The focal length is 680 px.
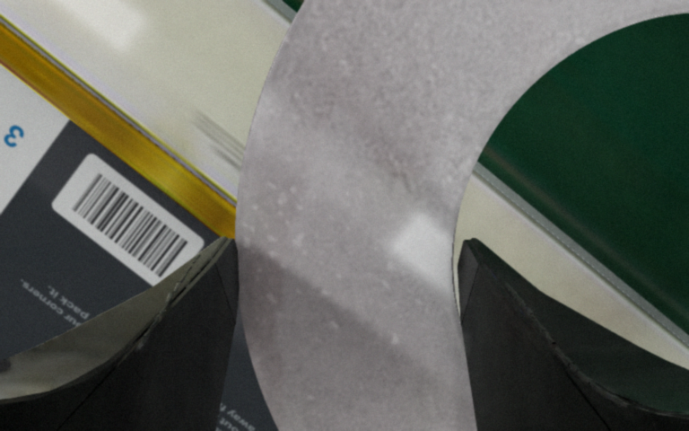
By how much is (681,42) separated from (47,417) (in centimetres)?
22.8

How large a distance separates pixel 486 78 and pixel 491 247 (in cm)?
10.3

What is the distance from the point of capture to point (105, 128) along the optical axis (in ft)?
0.76

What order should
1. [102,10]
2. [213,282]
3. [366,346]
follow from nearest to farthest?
[213,282] < [366,346] < [102,10]

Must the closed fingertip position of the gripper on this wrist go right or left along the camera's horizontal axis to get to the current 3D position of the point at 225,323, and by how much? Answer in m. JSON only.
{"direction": "left", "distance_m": 0.025}

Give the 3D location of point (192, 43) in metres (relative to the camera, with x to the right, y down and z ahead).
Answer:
(-0.051, -0.057, 0.228)

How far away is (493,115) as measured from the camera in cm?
14.4

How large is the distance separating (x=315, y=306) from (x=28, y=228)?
137 mm

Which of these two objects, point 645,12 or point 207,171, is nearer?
point 645,12

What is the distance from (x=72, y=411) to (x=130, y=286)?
17.6 centimetres

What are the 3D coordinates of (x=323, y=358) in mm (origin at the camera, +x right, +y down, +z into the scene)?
(-5, 32, 154)

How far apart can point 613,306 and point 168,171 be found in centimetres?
16.0

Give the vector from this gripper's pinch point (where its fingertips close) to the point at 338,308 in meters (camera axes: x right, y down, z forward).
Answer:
(-0.002, 0.017, 0.008)

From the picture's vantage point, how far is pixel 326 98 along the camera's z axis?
0.14m

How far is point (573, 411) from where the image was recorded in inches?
3.06

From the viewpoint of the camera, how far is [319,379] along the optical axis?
0.15 meters

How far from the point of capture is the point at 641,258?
23.9 centimetres

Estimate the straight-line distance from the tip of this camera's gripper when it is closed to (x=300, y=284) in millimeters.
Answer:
17

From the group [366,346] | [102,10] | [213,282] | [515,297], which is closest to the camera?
[515,297]

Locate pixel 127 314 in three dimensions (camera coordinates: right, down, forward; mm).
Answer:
(-31, 14, 99)

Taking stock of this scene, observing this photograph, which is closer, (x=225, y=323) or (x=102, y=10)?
(x=225, y=323)

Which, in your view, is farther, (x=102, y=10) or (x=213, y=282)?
(x=102, y=10)

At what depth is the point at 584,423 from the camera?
7.5 cm

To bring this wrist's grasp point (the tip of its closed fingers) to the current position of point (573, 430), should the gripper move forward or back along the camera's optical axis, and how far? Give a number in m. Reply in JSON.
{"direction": "back", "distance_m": 0.066}

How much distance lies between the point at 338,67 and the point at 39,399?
96mm

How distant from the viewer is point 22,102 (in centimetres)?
23.3

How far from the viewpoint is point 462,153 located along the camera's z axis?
0.14 m
